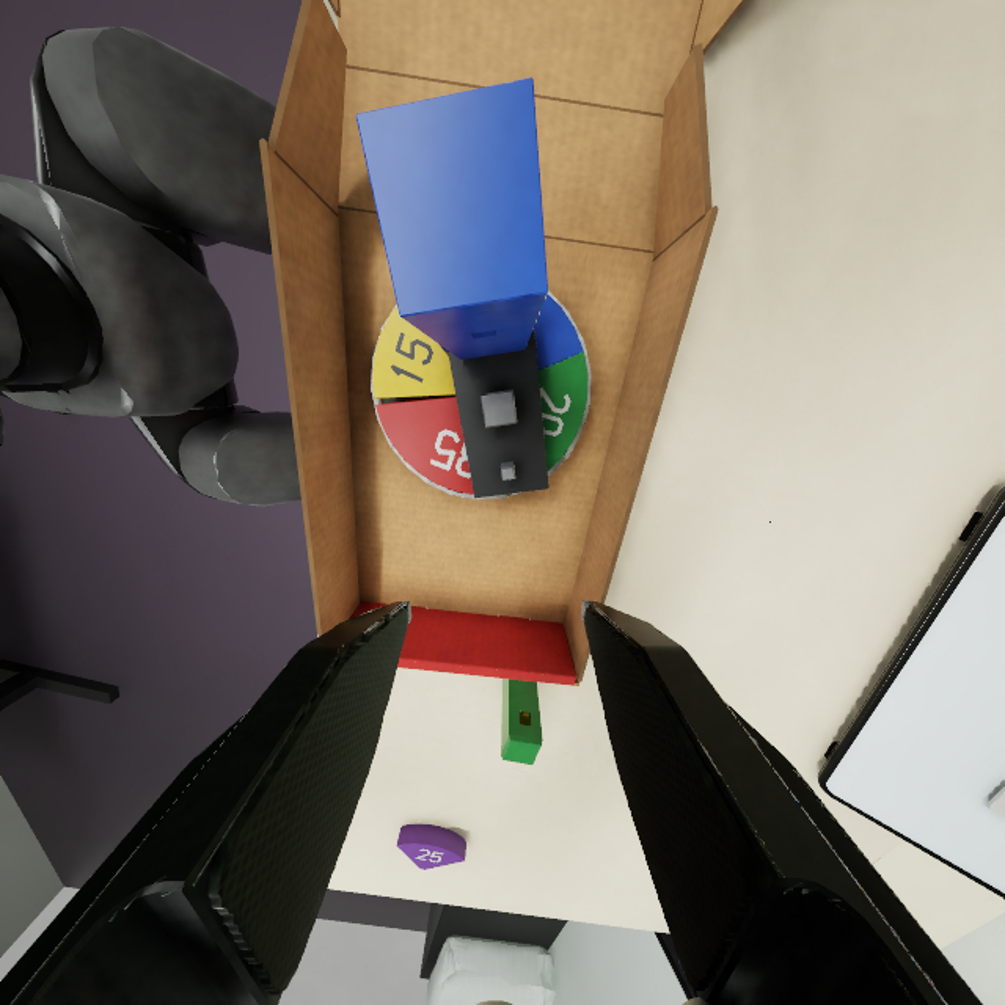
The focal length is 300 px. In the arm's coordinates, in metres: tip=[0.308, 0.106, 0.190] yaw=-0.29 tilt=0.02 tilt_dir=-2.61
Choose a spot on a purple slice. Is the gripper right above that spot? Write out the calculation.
Purple slice: pixel (427, 844)
Going straight down, the gripper lands at: (502, 486)
Error right in the picture ≈ -0.076 m
Error up in the picture ≈ -0.379 m
Picture right, in the arm's axes = (cos(yaw), sin(yaw)) = (cos(-0.29), sin(-0.29)) = (0.958, -0.286)
Picture up, in the arm's axes = (-sin(yaw), cos(yaw)) = (0.286, 0.958)
Move = error right × picture right + error up × picture up = -0.076 × (0.958, -0.286) + (-0.379) × (0.286, 0.958) = (-0.181, -0.341) m
Target = tip + move = (0.308, 0.106) + (-0.181, -0.341) = (0.127, -0.235) m
Length of the move = √((-0.181)² + (-0.341)²) = 0.386 m
Lined up (within 0.02 m)? 0.386 ≥ 0.02, so no
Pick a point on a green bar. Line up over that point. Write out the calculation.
Green bar: pixel (525, 745)
Going straight down, the gripper lands at: (502, 486)
Error right in the picture ≈ 0.015 m
Error up in the picture ≈ -0.152 m
Picture right, in the arm's axes = (cos(yaw), sin(yaw)) = (cos(-0.29), sin(-0.29)) = (0.958, -0.286)
Picture up, in the arm's axes = (-sin(yaw), cos(yaw)) = (0.286, 0.958)
Move = error right × picture right + error up × picture up = 0.015 × (0.958, -0.286) + (-0.152) × (0.286, 0.958) = (-0.029, -0.150) m
Target = tip + move = (0.308, 0.106) + (-0.029, -0.150) = (0.279, -0.044) m
Length of the move = √((-0.029)² + (-0.150)²) = 0.153 m
Lined up before the move (within 0.02 m)? 0.153 ≥ 0.02, so no
